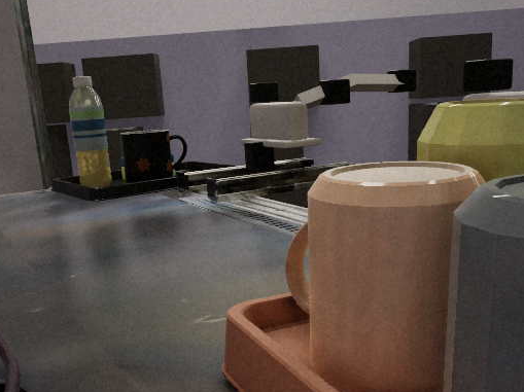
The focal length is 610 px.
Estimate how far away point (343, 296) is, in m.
0.25
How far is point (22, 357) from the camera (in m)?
0.38
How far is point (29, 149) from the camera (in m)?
1.16
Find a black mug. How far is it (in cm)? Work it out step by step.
Pixel: (151, 145)
Edges: (122, 158), (187, 150)
Apparent size = √((187 − 122)² + (158 − 150)²) = 65 px
Real size ≈ 11.7 cm
Distance from the camera = focal length × real size ÷ apparent size = 610 × 11.7 ÷ 65 = 109.8 cm
